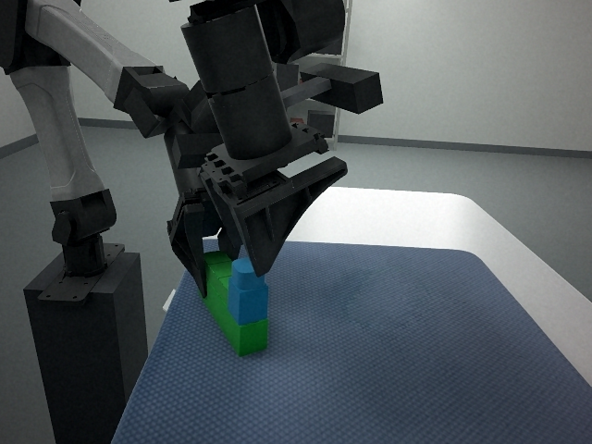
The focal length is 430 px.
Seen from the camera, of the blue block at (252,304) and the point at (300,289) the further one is the point at (300,289).
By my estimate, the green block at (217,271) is 482 mm from the camera.
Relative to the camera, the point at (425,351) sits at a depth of 466 mm.
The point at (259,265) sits 372 mm from the camera.
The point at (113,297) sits 688 mm from the camera.
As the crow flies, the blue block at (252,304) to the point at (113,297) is 367 mm.
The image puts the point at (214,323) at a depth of 486 mm.
